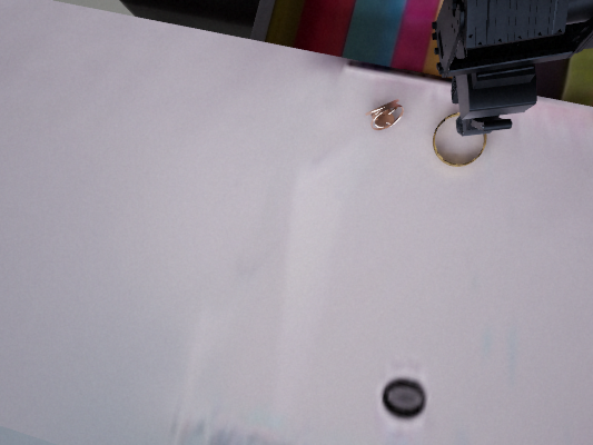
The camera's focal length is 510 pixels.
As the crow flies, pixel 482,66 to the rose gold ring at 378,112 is 0.209 m.
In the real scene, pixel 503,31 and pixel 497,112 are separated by 0.129 m, point to point.
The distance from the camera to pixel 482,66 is 0.381 m.
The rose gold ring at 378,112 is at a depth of 0.585 m.
